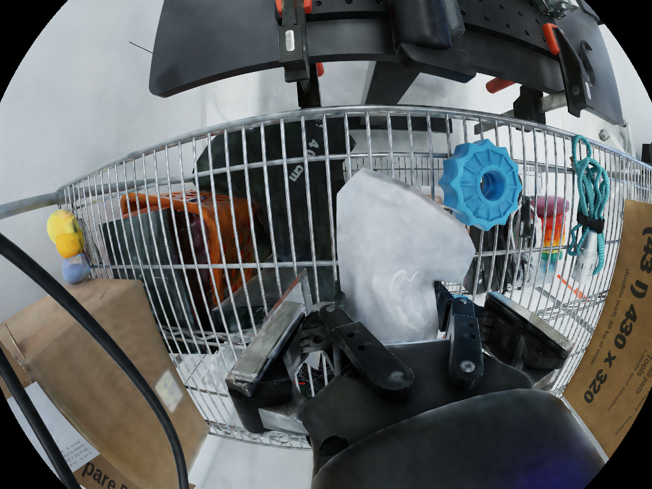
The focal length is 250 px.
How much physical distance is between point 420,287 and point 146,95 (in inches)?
34.50

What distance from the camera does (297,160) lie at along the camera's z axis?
0.221 metres

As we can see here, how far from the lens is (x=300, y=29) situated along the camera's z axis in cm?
11.5

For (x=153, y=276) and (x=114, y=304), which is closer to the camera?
(x=114, y=304)

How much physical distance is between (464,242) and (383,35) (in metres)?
0.180

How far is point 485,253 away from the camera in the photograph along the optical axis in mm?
231

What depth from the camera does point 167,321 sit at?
286 mm

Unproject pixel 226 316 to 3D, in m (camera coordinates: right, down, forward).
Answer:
(-0.188, 0.136, 0.425)

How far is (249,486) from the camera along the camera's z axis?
0.597 metres

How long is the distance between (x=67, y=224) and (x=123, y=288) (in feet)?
0.512

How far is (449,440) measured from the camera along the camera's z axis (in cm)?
2.7

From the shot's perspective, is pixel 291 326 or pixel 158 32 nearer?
pixel 291 326

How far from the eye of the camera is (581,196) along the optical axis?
0.577 feet

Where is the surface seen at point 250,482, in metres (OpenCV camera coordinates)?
(-0.301, 0.952, 0.613)

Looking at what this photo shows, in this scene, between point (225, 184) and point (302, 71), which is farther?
point (225, 184)

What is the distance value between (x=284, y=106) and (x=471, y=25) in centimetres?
82.9

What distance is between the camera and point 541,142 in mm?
753
